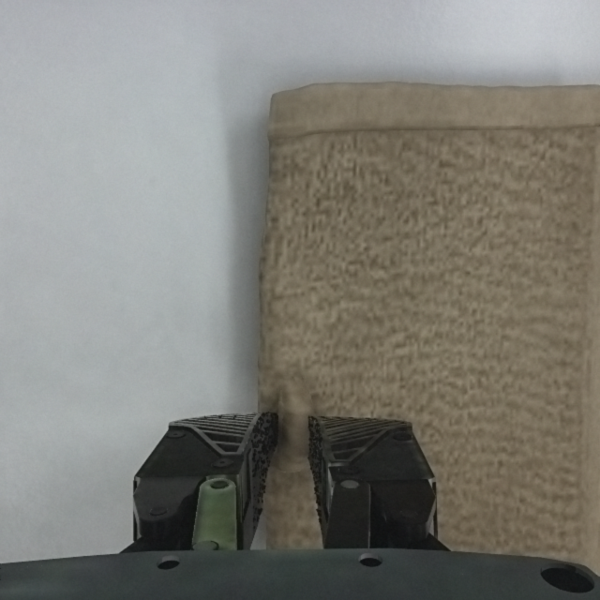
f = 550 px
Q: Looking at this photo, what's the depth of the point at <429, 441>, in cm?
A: 22.3 cm
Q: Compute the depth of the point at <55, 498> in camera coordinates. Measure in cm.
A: 19.6 cm
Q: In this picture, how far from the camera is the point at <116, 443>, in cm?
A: 19.9 cm
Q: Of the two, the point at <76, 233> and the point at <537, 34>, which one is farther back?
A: The point at <537, 34>
